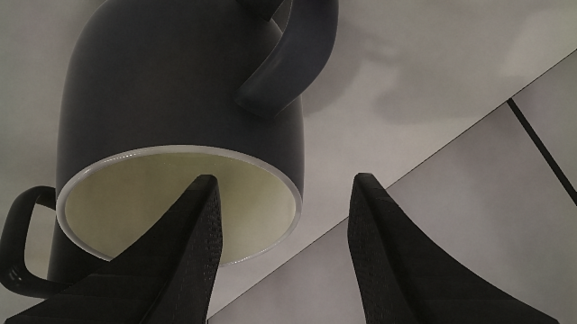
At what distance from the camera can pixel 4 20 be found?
0.162 m

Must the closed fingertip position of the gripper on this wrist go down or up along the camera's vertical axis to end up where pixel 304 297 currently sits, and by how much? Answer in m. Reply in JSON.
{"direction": "down", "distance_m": 0.104}

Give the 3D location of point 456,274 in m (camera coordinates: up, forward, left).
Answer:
(-0.022, 0.079, -0.033)

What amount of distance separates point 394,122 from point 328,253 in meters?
0.141

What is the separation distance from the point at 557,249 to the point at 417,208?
89 millimetres

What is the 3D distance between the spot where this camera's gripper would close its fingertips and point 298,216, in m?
0.014

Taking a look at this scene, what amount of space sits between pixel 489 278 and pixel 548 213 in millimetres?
47

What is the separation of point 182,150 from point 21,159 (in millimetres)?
171

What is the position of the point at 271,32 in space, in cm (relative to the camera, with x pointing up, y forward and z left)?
(4.8, 15.0, 0.6)

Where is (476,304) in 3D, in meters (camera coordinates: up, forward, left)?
(-0.024, 0.069, -0.032)

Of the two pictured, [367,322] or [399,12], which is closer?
[367,322]

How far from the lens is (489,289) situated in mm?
74

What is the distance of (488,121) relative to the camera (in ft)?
0.820

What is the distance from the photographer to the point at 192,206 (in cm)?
10.5

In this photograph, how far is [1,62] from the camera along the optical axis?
0.579 ft

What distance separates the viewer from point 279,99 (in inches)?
4.60

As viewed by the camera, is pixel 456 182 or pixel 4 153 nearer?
pixel 4 153

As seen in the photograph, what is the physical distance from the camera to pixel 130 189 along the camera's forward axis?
0.581 ft

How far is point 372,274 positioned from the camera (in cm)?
10.1

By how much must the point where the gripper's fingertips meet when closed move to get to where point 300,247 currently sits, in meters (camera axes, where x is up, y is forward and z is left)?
(-0.063, 0.233, -0.012)

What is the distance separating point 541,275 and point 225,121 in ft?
0.606

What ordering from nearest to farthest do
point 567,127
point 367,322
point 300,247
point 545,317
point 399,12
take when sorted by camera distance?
point 545,317
point 367,322
point 399,12
point 567,127
point 300,247

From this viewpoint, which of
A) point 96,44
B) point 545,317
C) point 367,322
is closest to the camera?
point 545,317

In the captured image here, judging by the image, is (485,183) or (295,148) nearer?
(295,148)

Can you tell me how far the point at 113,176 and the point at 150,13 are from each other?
0.075 meters

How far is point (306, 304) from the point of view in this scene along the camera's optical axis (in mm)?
347

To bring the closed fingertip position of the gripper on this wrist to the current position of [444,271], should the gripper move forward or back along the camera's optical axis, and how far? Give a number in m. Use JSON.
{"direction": "back", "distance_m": 0.050}
